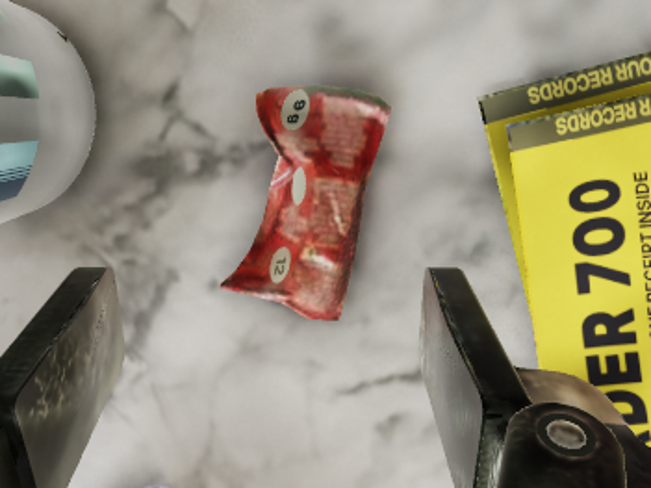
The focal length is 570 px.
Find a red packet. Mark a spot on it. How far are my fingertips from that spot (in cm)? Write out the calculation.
Where the fingertips would meet: pixel (273, 298), depth ≈ 11.3 cm
Red packet: pixel (292, 271), depth ≈ 15.8 cm
Forward = object depth - fingertip depth = 15.8 - 11.3 = 4.5 cm
Right of the fingertips ≈ 0.2 cm
Down from the fingertips ≈ 0.1 cm
Straight-line distance = √(forward² + right² + down²) = √(4.5² + 0.2² + 0.1²) = 4.5 cm
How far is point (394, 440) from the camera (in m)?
0.173
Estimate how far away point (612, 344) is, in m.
0.157
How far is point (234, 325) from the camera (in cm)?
17.7
